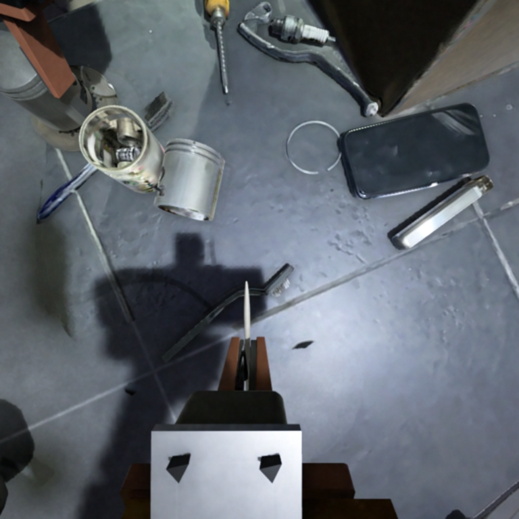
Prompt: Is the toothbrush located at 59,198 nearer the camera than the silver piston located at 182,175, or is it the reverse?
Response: The silver piston.

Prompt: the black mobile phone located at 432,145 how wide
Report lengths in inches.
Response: 3.2 in.

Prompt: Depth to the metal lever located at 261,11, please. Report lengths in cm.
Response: 27.4 cm.

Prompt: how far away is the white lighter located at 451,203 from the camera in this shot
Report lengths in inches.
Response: 10.1 in.

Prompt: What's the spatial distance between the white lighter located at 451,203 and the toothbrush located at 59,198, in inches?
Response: 16.2 in.

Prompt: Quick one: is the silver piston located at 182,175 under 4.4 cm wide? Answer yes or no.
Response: No.

